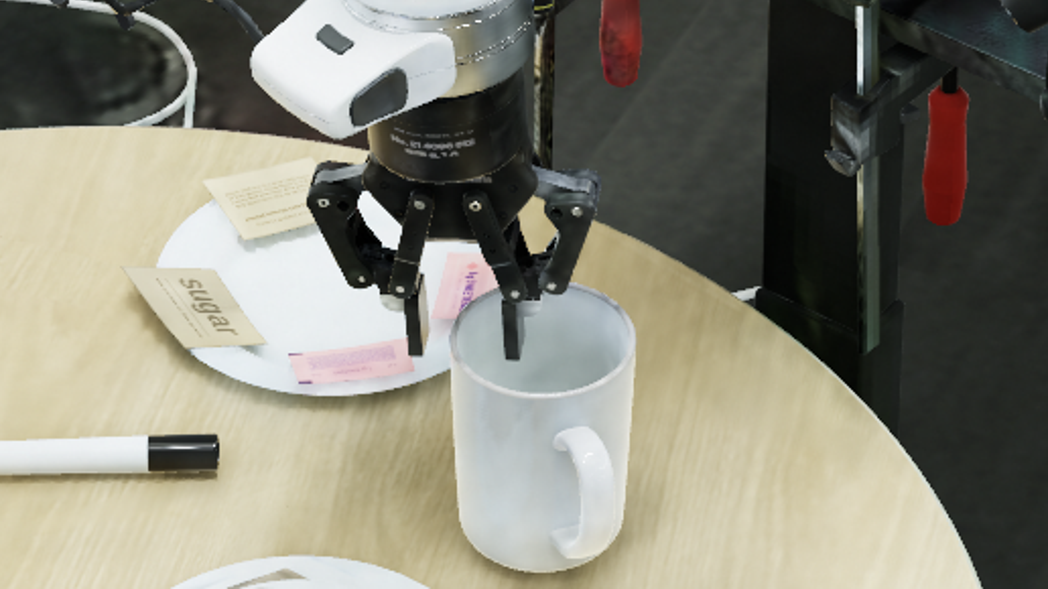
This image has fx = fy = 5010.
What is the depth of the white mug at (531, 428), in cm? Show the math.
Real size ≈ 8.5 cm
Opposite edges: (453, 432), (629, 424)
Size in pixels = sqrt((629 - 453)^2 + (432 - 424)^2) = 176 px
Distance from the camera = focal length * real size / size in pixels = 5010 * 8.5 / 176 = 242.0 cm
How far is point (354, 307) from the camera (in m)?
2.605
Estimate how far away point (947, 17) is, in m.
2.544
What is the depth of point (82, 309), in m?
2.605
